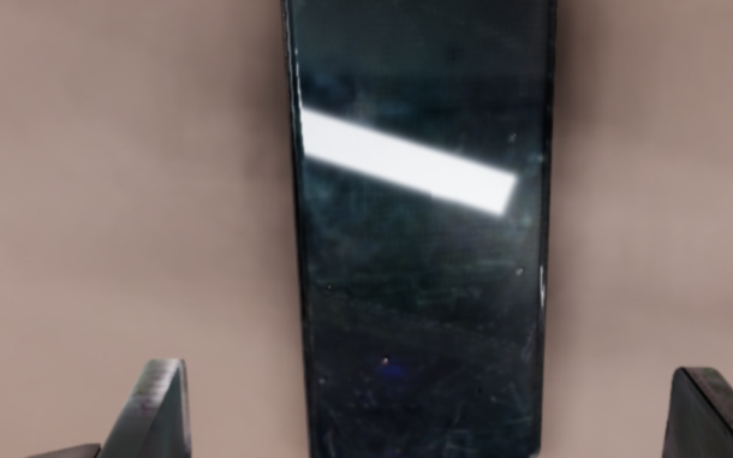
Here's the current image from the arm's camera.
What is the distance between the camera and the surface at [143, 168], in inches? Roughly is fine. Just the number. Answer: 10
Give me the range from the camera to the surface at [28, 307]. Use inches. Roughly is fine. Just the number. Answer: 10
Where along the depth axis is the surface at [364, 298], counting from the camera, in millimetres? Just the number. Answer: 249
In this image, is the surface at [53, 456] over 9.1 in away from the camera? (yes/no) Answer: No.
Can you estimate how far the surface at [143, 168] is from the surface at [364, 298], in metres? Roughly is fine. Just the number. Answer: 0.07
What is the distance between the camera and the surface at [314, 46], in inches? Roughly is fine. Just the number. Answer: 9
